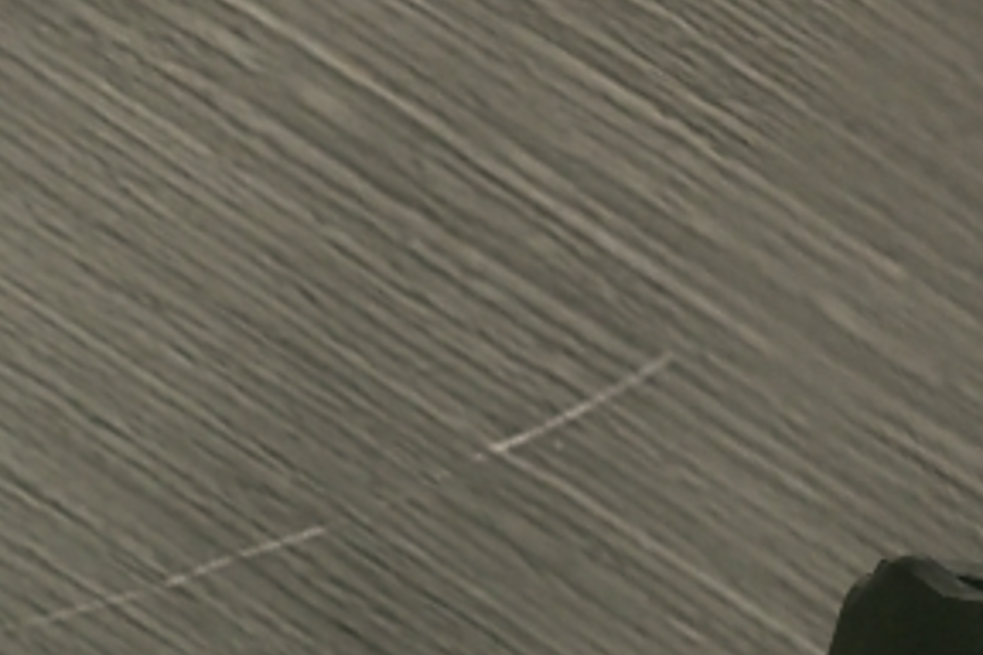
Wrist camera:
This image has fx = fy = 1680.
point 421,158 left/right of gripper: Right.
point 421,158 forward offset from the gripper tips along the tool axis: 0.114 meters.
